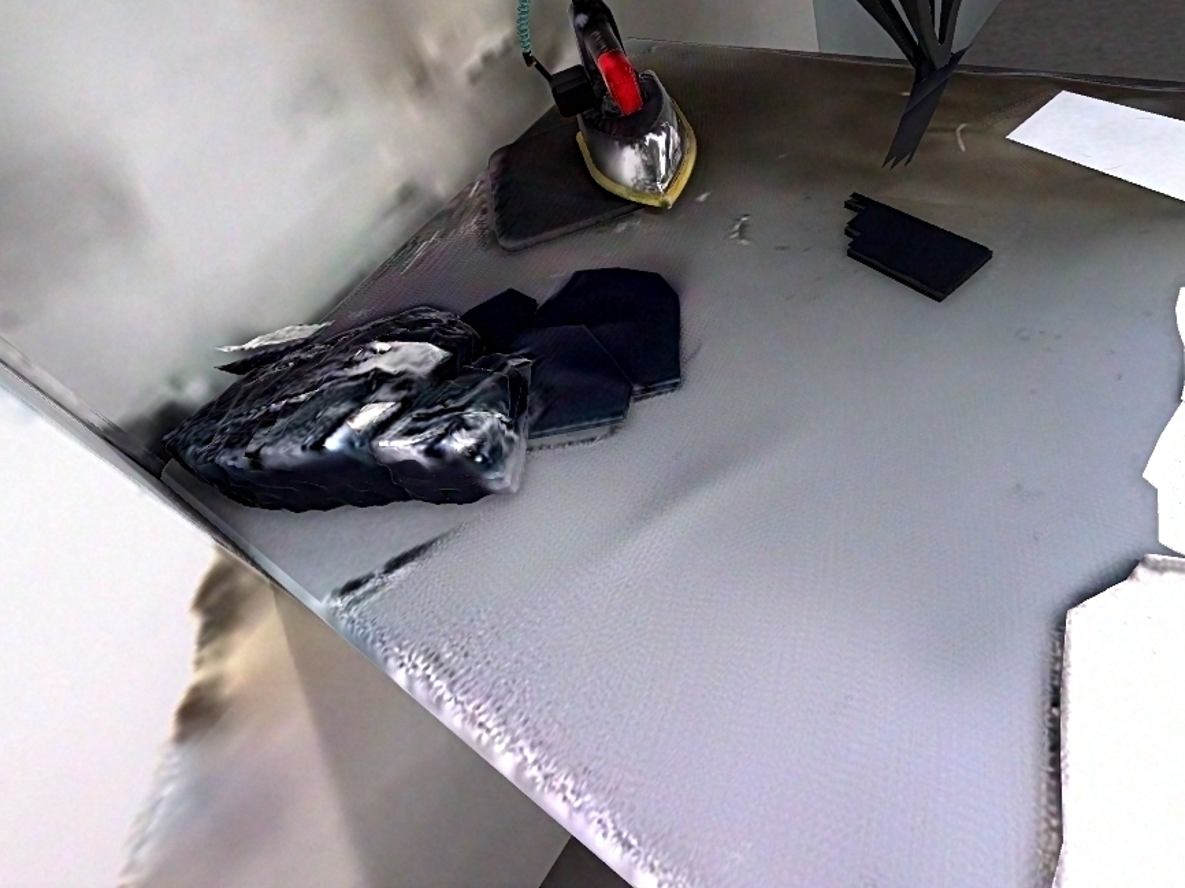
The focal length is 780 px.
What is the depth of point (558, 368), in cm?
64.4
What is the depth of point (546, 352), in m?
0.659
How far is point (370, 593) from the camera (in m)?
0.566
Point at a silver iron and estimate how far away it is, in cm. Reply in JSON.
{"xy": [642, 138], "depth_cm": 75.1}
